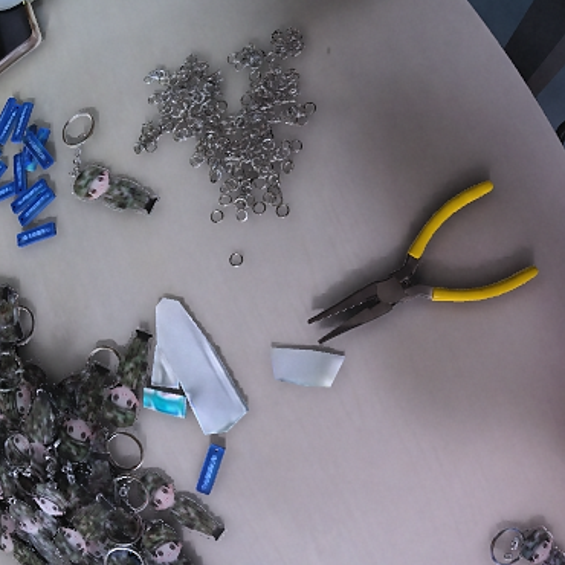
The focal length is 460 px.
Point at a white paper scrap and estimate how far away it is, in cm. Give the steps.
Position in the image: (316, 362)
Endpoints: (272, 365), (338, 370)
Apparent size = √((338 - 272)² + (370 - 365)²) = 66 px
Actual size ≈ 3.5 cm
Depth = focal length × actual size / apparent size = 460 × 3.5 / 66 = 24.4 cm
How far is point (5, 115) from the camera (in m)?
0.246
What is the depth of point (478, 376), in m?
0.242
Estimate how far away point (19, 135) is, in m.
0.249
